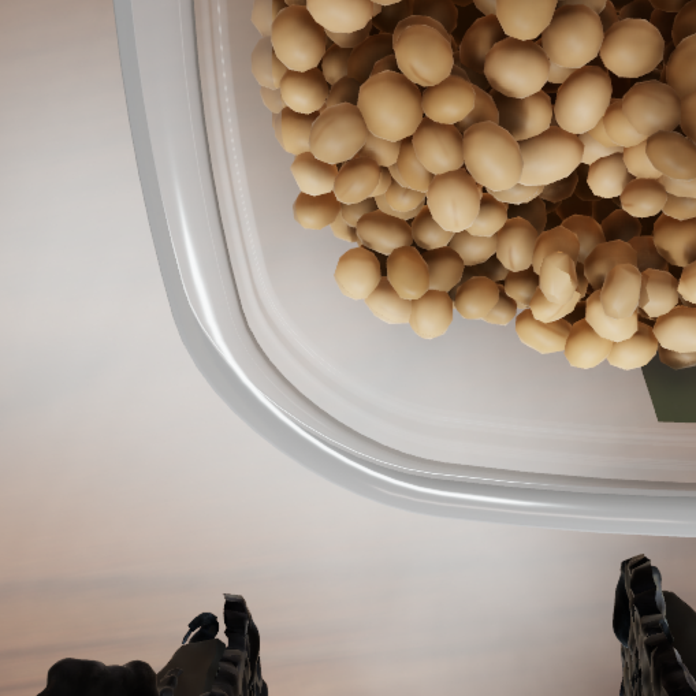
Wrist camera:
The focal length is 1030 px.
Question: What's the depth to the spot at pixel [301, 36], in centimetres? Number only.
Answer: 13.2

Question: What's the depth to the spot at pixel [401, 279], in centimetres? Number only.
Answer: 14.5

Question: What's the depth to the spot at pixel [14, 549], in centimetres? Number only.
Answer: 23.8

Question: What's the depth to the spot at pixel [535, 268], in centimetres? Number only.
Answer: 14.7

Question: What's the depth to the spot at pixel [197, 637], in centimetres? Number only.
Answer: 9.5

Question: What's the depth to the spot at pixel [56, 464], in centimetres? Number only.
Answer: 22.6

Question: I'd like the distance from the camera to the spot at pixel [348, 514]. Measure in centimetres. Number only.
Answer: 23.0

Question: How far is the spot at pixel [56, 464] located from the spot at pixel [197, 637], in centimetres? Number only.
Answer: 14.0

